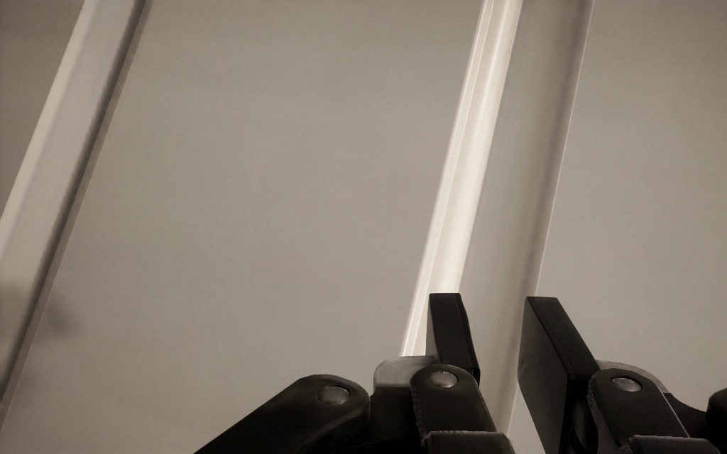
Prompt: please estimate depth for pixel [571, 32]
Use cm. No need to be exact. Number only.
Response: 33

Prompt: pixel [344, 48] or pixel [633, 303] nearer to camera
Response: pixel [633, 303]

Prompt: Guess how far pixel [95, 360] is from the lens. Use cm. No need to be exact. Number only.
Response: 34

Prompt: What's the spatial distance between pixel [571, 32] and pixel [633, 303]? Use cm. No need to be exact. Number only.
Response: 12

Prompt: What's the 3D distance pixel [95, 360] to pixel [172, 316]? Use cm. No need to be exact. Number only.
Response: 4

Prompt: How far from the camera would you say pixel [467, 291] is? Use cm. No need to be exact. Number only.
Response: 31

